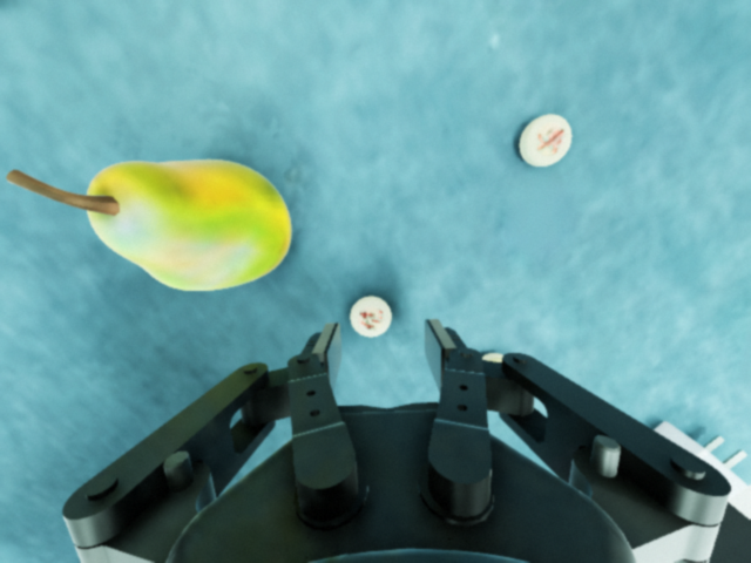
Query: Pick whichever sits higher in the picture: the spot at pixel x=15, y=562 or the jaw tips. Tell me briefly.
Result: In the picture, the jaw tips appear higher than the spot at pixel x=15, y=562.
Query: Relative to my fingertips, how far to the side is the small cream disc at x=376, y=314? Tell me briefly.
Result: 0.3 centimetres to the left, approximately.
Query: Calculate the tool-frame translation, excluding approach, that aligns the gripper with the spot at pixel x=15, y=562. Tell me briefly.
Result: About 30.4 centimetres to the left and 21.8 centimetres down.
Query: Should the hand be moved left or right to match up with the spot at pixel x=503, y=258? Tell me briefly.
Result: The spot at pixel x=503, y=258? right.
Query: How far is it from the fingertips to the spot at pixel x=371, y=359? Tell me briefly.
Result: 5.0 centimetres, roughly.
